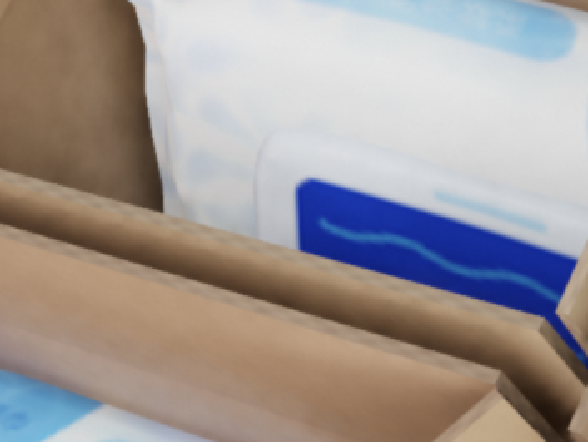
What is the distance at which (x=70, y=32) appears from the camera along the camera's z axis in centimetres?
47.0

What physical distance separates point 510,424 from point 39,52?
0.189 m

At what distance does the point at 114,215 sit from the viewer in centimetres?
34.8

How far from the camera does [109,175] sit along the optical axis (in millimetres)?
487

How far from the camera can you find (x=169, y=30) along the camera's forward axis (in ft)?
1.467

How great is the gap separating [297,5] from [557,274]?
70 millimetres

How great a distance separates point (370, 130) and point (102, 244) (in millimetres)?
79

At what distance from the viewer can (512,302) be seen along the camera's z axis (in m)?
0.424

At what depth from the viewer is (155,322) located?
0.357m

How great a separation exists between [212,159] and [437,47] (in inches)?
2.16

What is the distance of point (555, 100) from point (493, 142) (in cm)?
1.4

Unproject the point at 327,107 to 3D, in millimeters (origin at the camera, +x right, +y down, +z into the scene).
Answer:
(6, -21, 432)

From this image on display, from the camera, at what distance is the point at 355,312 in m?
0.333

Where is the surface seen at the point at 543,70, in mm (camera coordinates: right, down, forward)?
(44, -26, 412)

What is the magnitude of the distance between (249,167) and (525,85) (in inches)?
2.46

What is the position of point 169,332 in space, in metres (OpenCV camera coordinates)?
(-0.019, 0.017, 0.359)

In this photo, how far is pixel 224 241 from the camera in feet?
1.097

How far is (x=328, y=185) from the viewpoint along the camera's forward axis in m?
0.436
